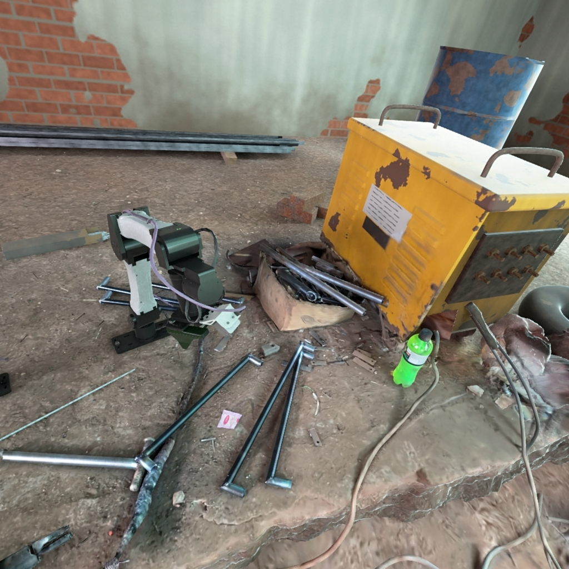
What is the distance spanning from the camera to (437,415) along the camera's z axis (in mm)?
958

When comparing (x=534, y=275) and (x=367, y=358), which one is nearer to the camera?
(x=534, y=275)

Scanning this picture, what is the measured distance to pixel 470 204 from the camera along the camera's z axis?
77.5cm

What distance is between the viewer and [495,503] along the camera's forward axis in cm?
102.2

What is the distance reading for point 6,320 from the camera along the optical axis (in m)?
1.062

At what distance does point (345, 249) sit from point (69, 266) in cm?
110.6

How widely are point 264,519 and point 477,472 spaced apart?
57.1cm

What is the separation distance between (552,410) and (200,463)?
3.494ft

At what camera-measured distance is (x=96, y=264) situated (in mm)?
1353

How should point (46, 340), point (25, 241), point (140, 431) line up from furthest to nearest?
point (25, 241) > point (46, 340) > point (140, 431)

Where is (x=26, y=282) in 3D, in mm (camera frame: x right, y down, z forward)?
(-951, -7, 1216)

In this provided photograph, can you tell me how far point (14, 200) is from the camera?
1670mm

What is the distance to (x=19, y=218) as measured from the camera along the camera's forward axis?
5.086 ft

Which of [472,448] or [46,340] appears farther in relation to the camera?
[46,340]

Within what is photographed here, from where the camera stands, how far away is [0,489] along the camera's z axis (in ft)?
2.293

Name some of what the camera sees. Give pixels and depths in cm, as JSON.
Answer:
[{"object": "leaning metal tube", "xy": [323, 286], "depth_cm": 115.1}, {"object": "t-shaped metal rod", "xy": [129, 462], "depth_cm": 75.2}, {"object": "dark pipe", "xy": [273, 462], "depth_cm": 77.7}, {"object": "cable", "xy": [316, 562], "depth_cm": 73.4}, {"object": "brown cardboard box", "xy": [307, 315], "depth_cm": 113.4}]

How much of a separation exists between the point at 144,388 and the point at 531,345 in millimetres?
1176

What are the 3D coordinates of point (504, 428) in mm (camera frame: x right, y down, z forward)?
(636, 415, 953)
